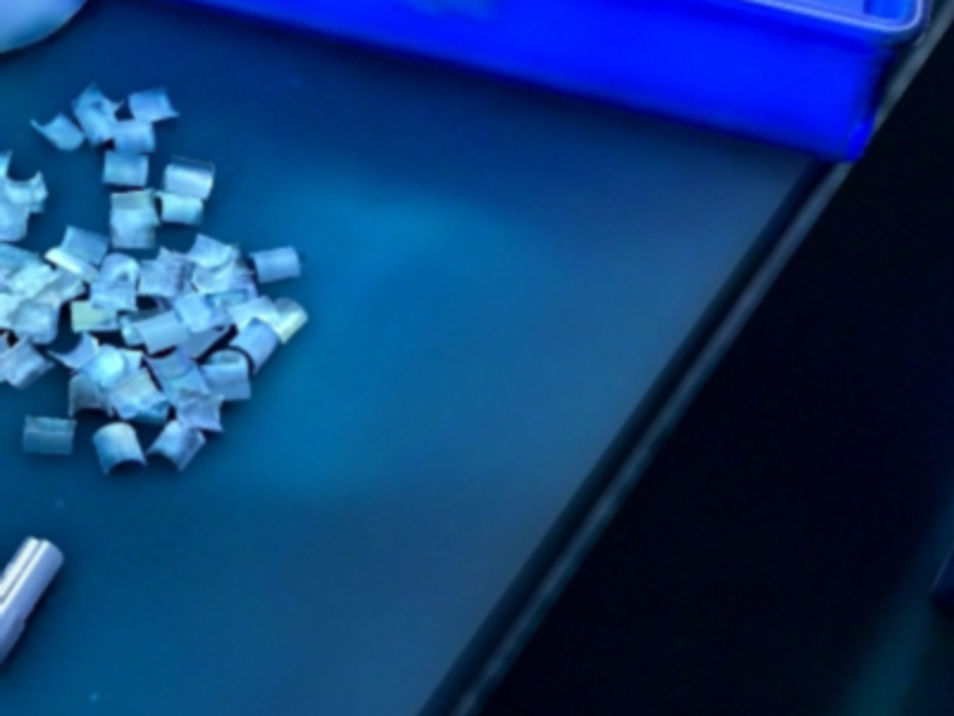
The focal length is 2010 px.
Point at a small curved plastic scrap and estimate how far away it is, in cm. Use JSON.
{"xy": [137, 387], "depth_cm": 54.5}
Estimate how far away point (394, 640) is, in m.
0.515
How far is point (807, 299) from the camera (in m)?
1.578
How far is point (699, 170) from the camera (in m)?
0.655
